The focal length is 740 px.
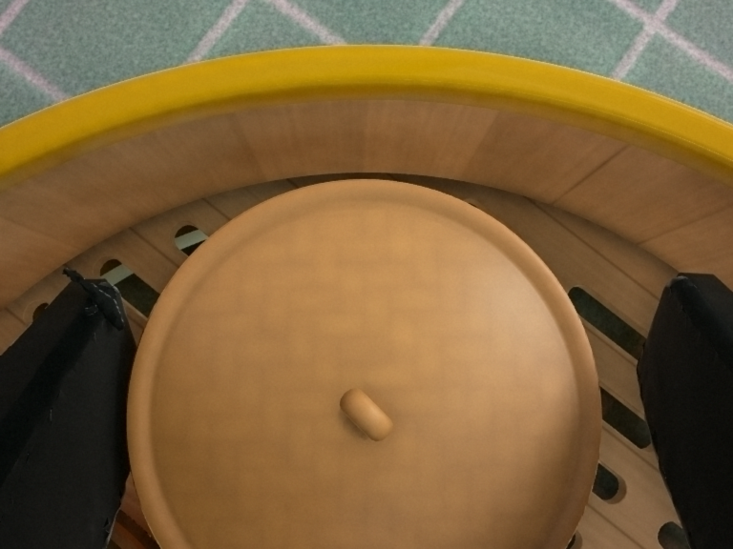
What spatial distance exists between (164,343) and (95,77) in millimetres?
93

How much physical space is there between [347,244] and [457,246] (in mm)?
14

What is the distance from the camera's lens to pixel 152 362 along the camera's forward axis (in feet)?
0.309

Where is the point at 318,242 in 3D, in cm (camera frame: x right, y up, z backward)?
(-0.6, 0.4, -9.5)

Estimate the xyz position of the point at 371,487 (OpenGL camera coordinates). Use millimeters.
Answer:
(1, -26, -90)

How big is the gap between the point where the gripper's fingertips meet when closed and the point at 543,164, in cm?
4.1

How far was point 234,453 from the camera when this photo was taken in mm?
91

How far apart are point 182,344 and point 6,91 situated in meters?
0.101

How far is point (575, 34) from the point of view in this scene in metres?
0.167

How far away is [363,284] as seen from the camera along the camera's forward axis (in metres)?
0.093

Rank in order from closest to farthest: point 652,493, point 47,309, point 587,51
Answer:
1. point 47,309
2. point 652,493
3. point 587,51

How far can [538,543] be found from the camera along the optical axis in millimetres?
93

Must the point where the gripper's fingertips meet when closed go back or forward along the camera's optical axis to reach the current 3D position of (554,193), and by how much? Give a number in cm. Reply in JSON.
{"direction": "forward", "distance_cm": 3.2}

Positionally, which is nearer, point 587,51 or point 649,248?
point 649,248

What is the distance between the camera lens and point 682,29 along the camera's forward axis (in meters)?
0.167

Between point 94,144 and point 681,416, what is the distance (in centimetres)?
8.4

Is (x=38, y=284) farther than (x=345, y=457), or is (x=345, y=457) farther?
(x=38, y=284)

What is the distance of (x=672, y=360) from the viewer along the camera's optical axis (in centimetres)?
9.5

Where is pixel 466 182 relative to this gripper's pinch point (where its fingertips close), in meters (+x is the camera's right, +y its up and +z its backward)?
(0.015, 0.025, -0.040)

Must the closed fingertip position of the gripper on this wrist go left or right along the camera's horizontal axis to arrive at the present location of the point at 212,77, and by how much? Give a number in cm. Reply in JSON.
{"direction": "left", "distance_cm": 2.4}

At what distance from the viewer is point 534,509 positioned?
93 millimetres

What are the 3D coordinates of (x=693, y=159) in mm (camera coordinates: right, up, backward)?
(43, 15, -97)

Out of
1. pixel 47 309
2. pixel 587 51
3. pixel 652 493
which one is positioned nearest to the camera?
pixel 47 309

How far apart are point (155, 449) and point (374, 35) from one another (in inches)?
4.29

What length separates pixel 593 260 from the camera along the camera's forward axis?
142 mm

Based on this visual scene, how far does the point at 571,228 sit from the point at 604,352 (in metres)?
0.025

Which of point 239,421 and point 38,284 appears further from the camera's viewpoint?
point 38,284
